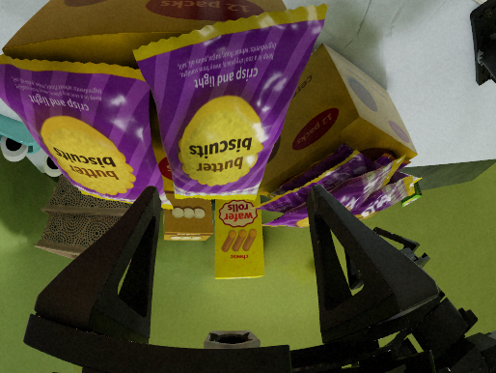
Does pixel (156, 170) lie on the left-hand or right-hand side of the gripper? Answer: Left
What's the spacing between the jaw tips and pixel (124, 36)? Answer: 9.0 centimetres
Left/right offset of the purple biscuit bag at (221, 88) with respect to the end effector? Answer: 0.7 centimetres left
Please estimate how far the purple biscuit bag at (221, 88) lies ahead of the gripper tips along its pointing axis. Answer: 1.9 centimetres
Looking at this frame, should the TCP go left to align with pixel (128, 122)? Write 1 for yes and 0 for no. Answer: 1
